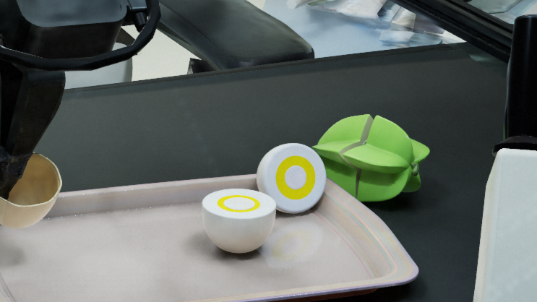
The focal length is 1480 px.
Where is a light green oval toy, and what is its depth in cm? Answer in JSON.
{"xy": [394, 152], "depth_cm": 82.5}
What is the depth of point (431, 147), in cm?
92.7
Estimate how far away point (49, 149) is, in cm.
93.0
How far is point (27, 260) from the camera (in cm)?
77.8
